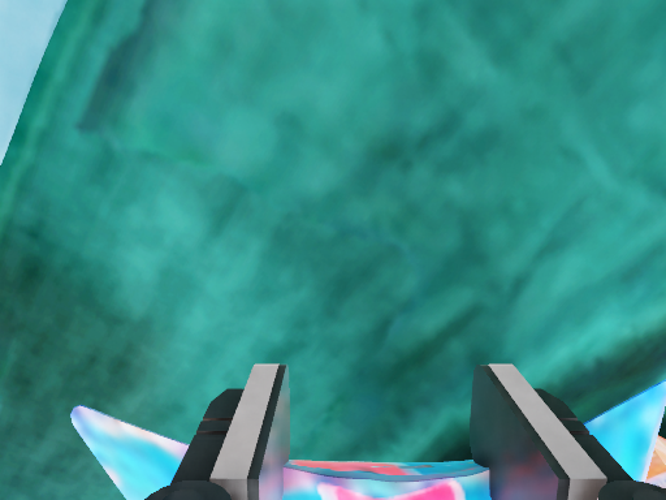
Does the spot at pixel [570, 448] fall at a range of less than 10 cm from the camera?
yep
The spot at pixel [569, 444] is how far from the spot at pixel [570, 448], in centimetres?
about 0.1 cm
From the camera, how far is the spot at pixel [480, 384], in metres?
about 0.098 m
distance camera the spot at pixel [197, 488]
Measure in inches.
about 2.4 in
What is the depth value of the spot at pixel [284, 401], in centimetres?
about 9.4 cm
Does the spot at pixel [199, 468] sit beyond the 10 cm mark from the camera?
nope
